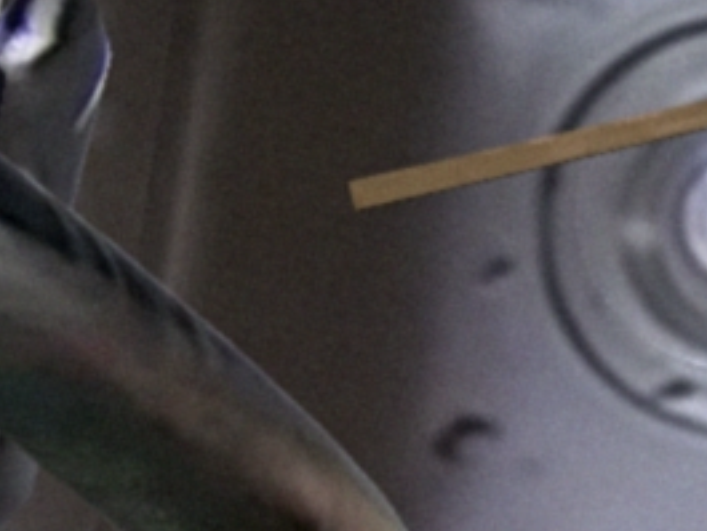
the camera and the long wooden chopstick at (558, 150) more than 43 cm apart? yep
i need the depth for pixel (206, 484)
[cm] 48.2 cm
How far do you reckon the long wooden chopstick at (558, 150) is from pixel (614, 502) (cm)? 9.0 cm
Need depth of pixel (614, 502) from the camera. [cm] 104.1 cm
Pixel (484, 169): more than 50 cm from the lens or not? yep
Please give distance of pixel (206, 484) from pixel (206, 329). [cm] 1.8 cm
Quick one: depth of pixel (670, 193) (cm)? 106.0 cm
